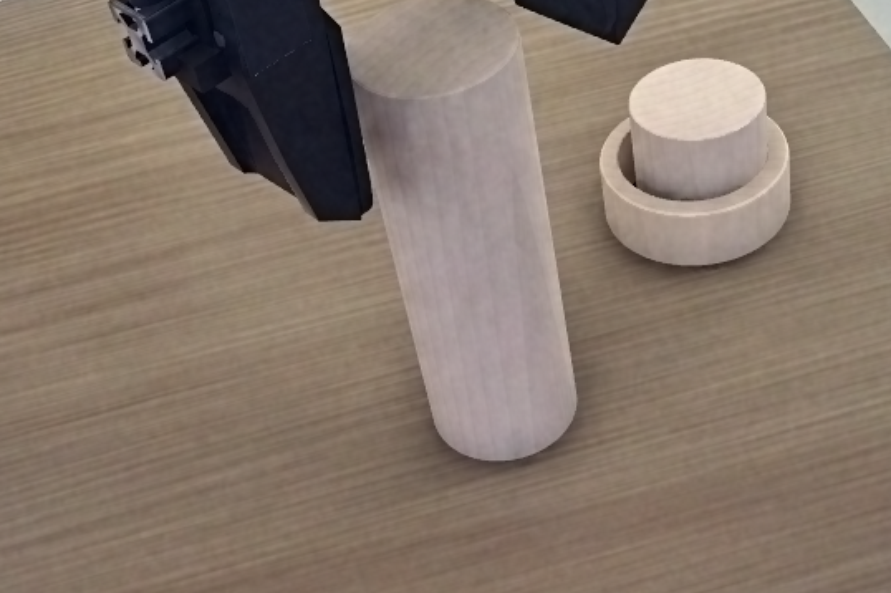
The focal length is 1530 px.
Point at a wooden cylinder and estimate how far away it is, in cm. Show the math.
Position in the image: (671, 106)
Opposite edges: (631, 136), (766, 122)
Size in pixels = sqrt((766 - 631)^2 + (136 - 122)^2) = 136 px
True size: about 2.9 cm
Distance = focal length * true size / size in pixels = 1530 * 2.9 / 136 = 32.6 cm
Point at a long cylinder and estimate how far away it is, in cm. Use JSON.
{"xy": [464, 62], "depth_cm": 25.0}
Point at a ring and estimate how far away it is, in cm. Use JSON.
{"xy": [689, 229], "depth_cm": 32.7}
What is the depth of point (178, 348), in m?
0.345
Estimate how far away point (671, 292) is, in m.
0.330
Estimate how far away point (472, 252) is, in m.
0.266
